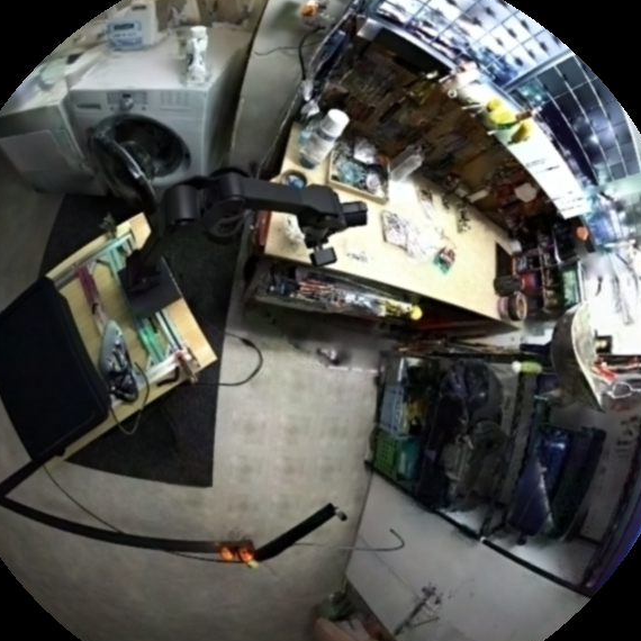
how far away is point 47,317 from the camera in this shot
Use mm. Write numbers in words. four hundred sixty-two millimetres
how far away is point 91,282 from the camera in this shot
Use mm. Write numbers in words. six hundred thirty-six millimetres
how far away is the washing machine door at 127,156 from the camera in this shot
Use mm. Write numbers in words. six hundred eighty-eight millimetres
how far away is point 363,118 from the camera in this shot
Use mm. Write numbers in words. seven hundred seventy-four millimetres
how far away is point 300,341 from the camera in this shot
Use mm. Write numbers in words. one thousand seven hundred twenty-eight millimetres
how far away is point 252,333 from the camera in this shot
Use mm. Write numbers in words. one thousand six hundred ten millimetres
